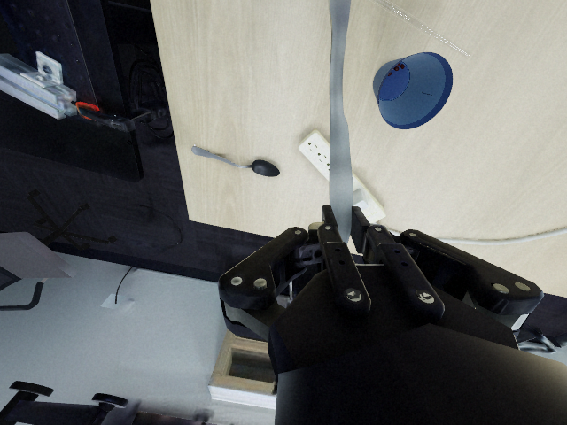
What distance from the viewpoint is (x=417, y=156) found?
40.7cm

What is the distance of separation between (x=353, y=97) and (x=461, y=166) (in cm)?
26.8

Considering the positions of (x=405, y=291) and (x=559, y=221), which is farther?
(x=559, y=221)

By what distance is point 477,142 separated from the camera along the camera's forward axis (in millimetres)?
373

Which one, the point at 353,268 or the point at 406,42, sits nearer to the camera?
the point at 353,268

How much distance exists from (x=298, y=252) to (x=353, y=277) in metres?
0.04

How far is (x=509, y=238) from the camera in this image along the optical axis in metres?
0.49

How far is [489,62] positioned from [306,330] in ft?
1.56

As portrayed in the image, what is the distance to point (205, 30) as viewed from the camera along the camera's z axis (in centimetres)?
34.5

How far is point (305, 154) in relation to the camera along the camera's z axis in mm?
418

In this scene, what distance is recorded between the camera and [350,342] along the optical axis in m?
0.06

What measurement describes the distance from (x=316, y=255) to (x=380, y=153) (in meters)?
0.37

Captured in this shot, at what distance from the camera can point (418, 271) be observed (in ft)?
0.27

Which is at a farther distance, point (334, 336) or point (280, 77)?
point (280, 77)

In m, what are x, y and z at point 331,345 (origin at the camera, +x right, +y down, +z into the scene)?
(0.015, 0.040, 0.062)

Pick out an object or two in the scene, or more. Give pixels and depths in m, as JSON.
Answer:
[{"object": "blue cup", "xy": [394, 97], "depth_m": 0.352}, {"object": "straw", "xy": [444, 38], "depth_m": 0.289}, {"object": "white power cord", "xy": [534, 238], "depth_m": 0.468}, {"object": "tablespoon", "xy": [267, 167], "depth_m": 0.478}, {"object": "metal cutlery", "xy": [338, 124], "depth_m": 0.168}]

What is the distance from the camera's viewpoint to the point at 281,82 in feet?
1.22

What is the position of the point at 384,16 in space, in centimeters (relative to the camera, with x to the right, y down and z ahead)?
(14.9, -28.6, 29.4)
